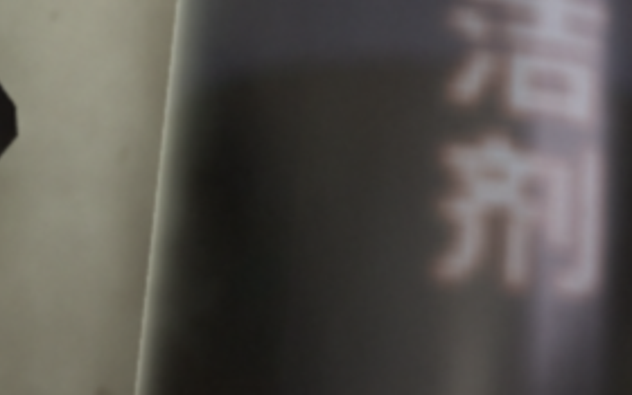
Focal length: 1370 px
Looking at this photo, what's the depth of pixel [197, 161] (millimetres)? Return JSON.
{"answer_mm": 110}
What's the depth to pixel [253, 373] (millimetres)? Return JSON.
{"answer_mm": 99}
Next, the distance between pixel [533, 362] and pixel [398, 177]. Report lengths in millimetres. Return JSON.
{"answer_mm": 16}
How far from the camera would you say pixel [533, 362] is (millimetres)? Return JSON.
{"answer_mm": 96}
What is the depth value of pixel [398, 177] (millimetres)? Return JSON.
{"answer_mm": 99}
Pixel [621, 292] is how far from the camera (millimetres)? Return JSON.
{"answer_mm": 100}
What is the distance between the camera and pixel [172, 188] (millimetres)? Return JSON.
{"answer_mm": 113}
